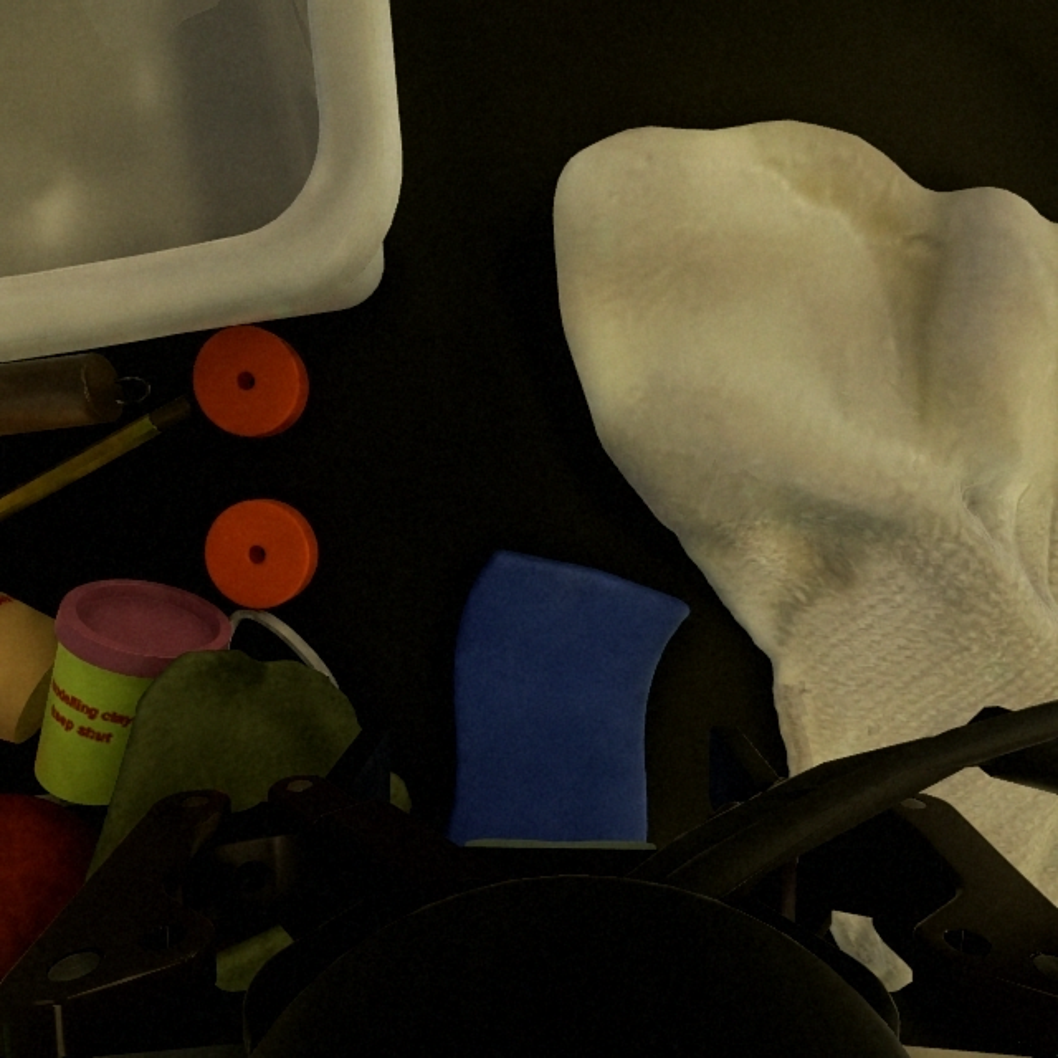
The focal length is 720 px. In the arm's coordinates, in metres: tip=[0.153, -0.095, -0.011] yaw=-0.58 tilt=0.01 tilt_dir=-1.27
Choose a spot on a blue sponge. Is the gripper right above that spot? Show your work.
Blue sponge: at (554, 714)
Spot straight below the gripper: (545, 715)
Error right in the image ≈ 0.003 m
Error up in the image ≈ -0.001 m
Image right, in the arm's axes = (cos(yaw), sin(yaw)) = (cos(-0.58), sin(-0.58)) = (0.836, -0.548)
Image up, in the arm's axes = (-sin(yaw), cos(yaw)) = (0.548, 0.836)
Move = error right * image right + error up * image up = 0.003 * (0.836, -0.548) + (-0.001) * (0.548, 0.836) = (0.002, -0.002) m
Target = tip + move = (0.153, -0.095) + (0.002, -0.002) = (0.155, -0.097) m
Distance to move = sqrt(0.002^2 + (-0.002)^2) = 0.003 m
Lined up (within 0.02 m)? 0.003 < 0.02, so yes
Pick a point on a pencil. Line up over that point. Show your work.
Pencil: at (142, 433)
Spot straight below the gripper: (545, 715)
Error right in the image ≈ -0.131 m
Error up in the image ≈ 0.090 m
Image right, in the arm's axes = (cos(yaw), sin(yaw)) = (cos(-0.58), sin(-0.58)) = (0.836, -0.548)
Image up, in the arm's axes = (-sin(yaw), cos(yaw)) = (0.548, 0.836)
Move = error right * image right + error up * image up = -0.131 * (0.836, -0.548) + 0.090 * (0.548, 0.836) = (-0.060, 0.147) m
Target = tip + move = (0.153, -0.095) + (-0.060, 0.147) = (0.093, 0.052) m
Distance to move = sqrt((-0.060)^2 + 0.147^2) = 0.159 m
Lined up before moving (within 0.02 m)? 0.159 >= 0.02, so no
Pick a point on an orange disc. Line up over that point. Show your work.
Orange disc: at (227, 390)
Spot straight below the gripper: (545, 715)
Error right in the image ≈ -0.101 m
Error up in the image ≈ 0.103 m
Image right, in the arm's axes = (cos(yaw), sin(yaw)) = (cos(-0.58), sin(-0.58)) = (0.836, -0.548)
Image up, in the arm's axes = (-sin(yaw), cos(yaw)) = (0.548, 0.836)
Move = error right * image right + error up * image up = -0.101 * (0.836, -0.548) + 0.103 * (0.548, 0.836) = (-0.028, 0.141) m
Target = tip + move = (0.153, -0.095) + (-0.028, 0.141) = (0.125, 0.046) m
Distance to move = sqrt((-0.028)^2 + 0.141^2) = 0.144 m
Lined up before moving (within 0.02 m)? 0.144 >= 0.02, so no
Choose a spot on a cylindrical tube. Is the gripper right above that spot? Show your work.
Cylindrical tube: at (52, 392)
Spot straight below the gripper: (545, 715)
Error right in the image ≈ -0.151 m
Error up in the image ≈ 0.102 m
Image right, in the arm's axes = (cos(yaw), sin(yaw)) = (cos(-0.58), sin(-0.58)) = (0.836, -0.548)
Image up, in the arm's axes = (-sin(yaw), cos(yaw)) = (0.548, 0.836)
Move = error right * image right + error up * image up = -0.151 * (0.836, -0.548) + 0.102 * (0.548, 0.836) = (-0.070, 0.168) m
Target = tip + move = (0.153, -0.095) + (-0.070, 0.168) = (0.083, 0.073) m
Distance to move = sqrt((-0.070)^2 + 0.168^2) = 0.182 m
Lined up (within 0.02 m)? 0.182 >= 0.02, so no
